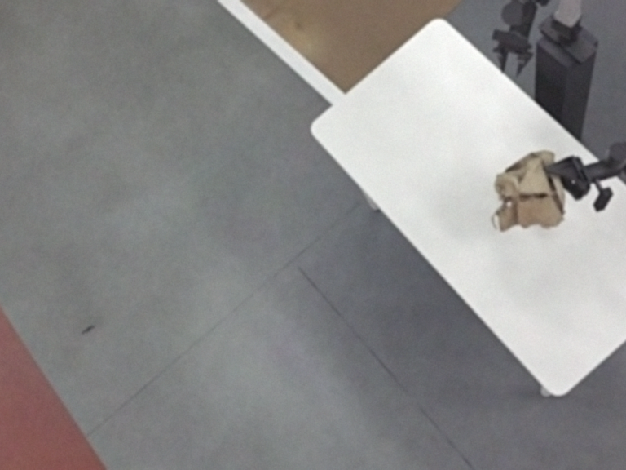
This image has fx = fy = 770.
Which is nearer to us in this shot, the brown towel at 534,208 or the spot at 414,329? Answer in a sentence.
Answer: The brown towel at 534,208 sits closer.
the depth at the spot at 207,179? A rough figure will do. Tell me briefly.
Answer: 360 centimetres.
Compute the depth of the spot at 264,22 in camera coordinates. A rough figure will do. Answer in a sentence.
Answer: It's about 376 centimetres away.
